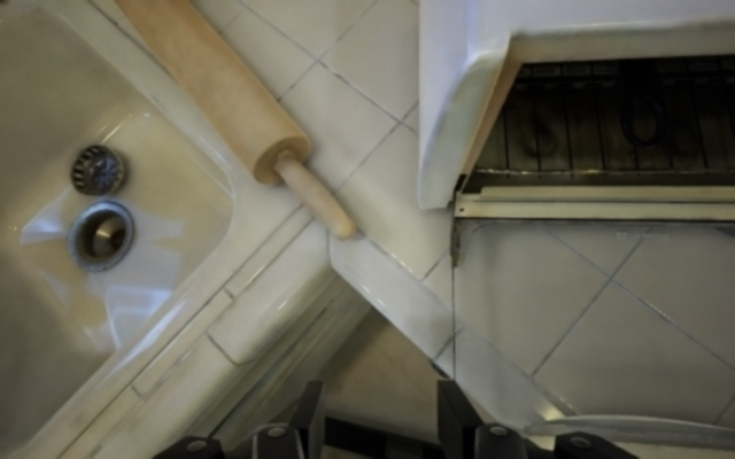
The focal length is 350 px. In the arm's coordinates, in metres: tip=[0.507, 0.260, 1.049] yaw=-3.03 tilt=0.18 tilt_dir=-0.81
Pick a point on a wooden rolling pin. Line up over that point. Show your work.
Wooden rolling pin: pixel (276, 161)
Spot straight below the gripper: (404, 319)
Offset right in the image ~ -0.096 m
Offset up in the image ~ 0.162 m
Image right, in the arm's axes = (cos(yaw), sin(yaw)) = (cos(-3.03), sin(-3.03)) = (-0.994, -0.111)
Image up, in the arm's axes = (-sin(yaw), cos(yaw)) = (0.111, -0.994)
Move = offset right * image right + offset up * image up = -0.096 * (-0.994, -0.111) + 0.162 * (0.111, -0.994) = (0.113, -0.150) m
Target = tip + move = (0.507, 0.260) + (0.113, -0.150) = (0.620, 0.110) m
Distance to move = sqrt(0.113**2 + (-0.150)**2) = 0.188 m
Lined up already (within 0.02 m)? 0.188 >= 0.02, so no
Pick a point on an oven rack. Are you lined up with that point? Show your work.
Oven rack: pixel (645, 170)
Spot straight below the gripper: (404, 319)
Offset right in the image ~ 0.167 m
Offset up in the image ~ 0.125 m
Image right, in the arm's axes = (cos(yaw), sin(yaw)) = (cos(-3.03), sin(-3.03)) = (-0.994, -0.111)
Image up, in the arm's axes = (-sin(yaw), cos(yaw)) = (0.111, -0.994)
Move = offset right * image right + offset up * image up = 0.167 * (-0.994, -0.111) + 0.125 * (0.111, -0.994) = (-0.152, -0.143) m
Target = tip + move = (0.507, 0.260) + (-0.152, -0.143) = (0.355, 0.117) m
Distance to move = sqrt((-0.152)**2 + (-0.143)**2) = 0.209 m
Lined up (within 0.02 m)? 0.209 >= 0.02, so no
